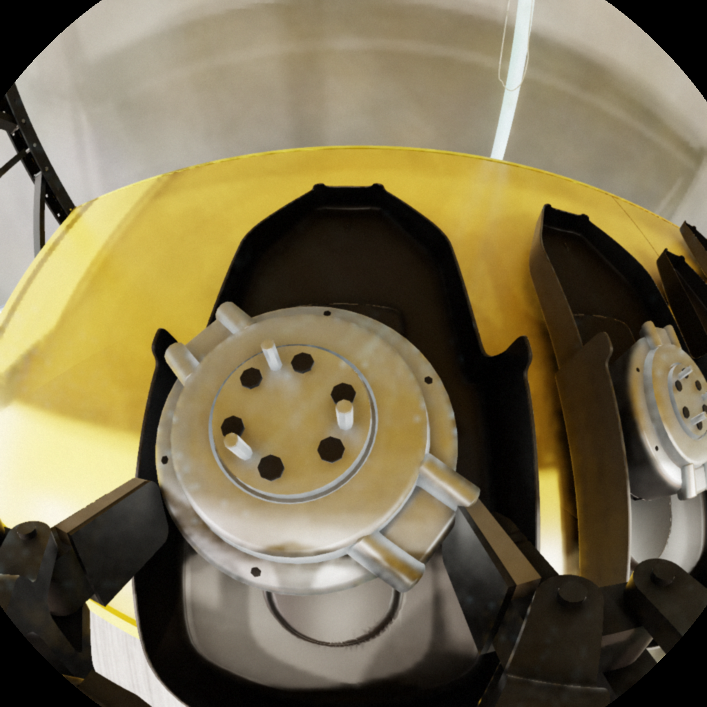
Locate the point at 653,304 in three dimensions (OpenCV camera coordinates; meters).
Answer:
(0.243, -0.039, 0.153)

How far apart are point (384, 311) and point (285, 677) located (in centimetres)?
19.9

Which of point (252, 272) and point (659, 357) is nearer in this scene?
point (659, 357)

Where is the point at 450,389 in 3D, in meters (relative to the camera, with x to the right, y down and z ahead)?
(0.048, 0.018, 0.142)

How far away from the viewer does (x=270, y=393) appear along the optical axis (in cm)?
7.7

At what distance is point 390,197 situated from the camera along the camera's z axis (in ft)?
0.64

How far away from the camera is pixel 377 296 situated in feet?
0.59

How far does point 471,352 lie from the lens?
0.13m

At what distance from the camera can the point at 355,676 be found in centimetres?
7.6

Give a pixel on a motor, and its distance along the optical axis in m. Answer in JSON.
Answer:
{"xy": [268, 420], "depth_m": 0.072}

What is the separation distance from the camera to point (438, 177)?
272mm

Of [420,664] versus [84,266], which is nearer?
[420,664]

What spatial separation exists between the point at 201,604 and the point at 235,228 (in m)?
0.27

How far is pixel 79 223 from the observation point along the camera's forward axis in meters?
0.29

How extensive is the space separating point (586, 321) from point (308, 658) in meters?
0.26

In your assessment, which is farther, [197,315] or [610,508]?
[197,315]

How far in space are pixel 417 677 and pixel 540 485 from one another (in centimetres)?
11.3

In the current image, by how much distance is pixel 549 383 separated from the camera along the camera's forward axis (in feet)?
0.50
